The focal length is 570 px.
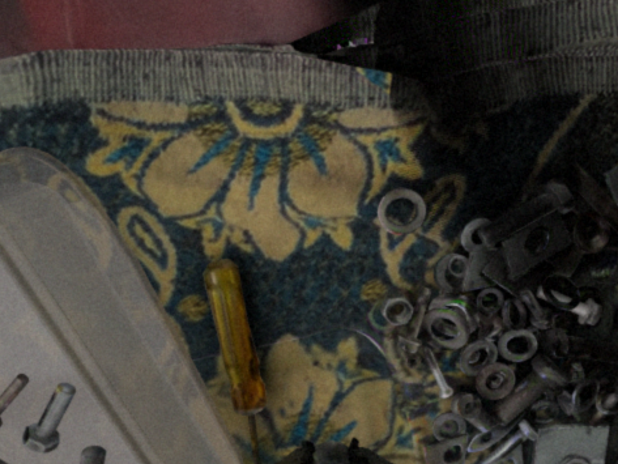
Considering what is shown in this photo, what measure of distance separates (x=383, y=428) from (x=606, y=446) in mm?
126

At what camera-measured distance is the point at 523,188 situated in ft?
0.936

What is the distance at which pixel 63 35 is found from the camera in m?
0.274

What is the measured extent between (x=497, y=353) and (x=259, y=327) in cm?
12.7

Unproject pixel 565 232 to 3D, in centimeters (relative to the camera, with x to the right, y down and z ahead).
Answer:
(12.8, 0.0, 28.3)

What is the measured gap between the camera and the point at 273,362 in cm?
30.6

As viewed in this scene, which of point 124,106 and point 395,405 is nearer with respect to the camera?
point 124,106

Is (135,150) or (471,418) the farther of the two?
(471,418)

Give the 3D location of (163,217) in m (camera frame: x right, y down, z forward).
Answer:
(-0.072, -0.007, 0.284)

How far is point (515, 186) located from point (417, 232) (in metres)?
0.054

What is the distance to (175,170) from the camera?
278mm

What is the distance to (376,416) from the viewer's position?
1.036ft

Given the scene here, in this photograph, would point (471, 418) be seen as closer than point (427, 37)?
No

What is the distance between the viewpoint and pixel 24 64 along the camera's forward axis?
256 millimetres

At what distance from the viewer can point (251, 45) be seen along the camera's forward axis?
0.910ft

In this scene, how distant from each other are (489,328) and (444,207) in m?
0.065

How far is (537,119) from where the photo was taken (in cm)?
27.7
